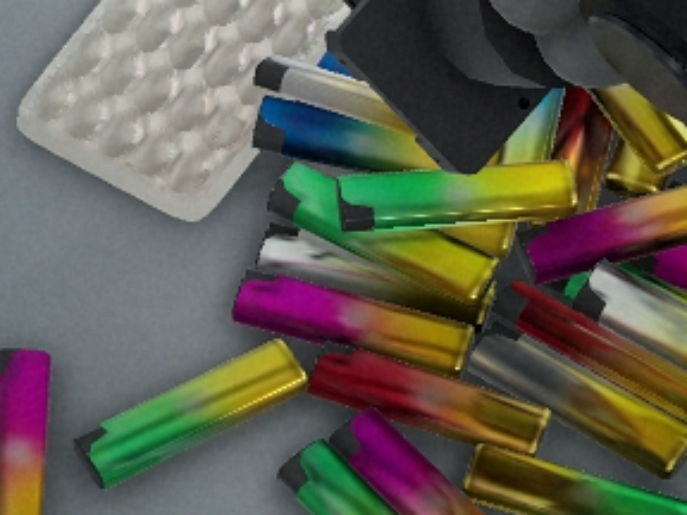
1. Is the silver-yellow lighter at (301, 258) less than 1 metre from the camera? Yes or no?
No.
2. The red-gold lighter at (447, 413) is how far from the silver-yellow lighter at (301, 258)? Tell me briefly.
roughly 0.08 metres
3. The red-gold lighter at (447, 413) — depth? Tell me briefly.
Close to 1.87 metres.
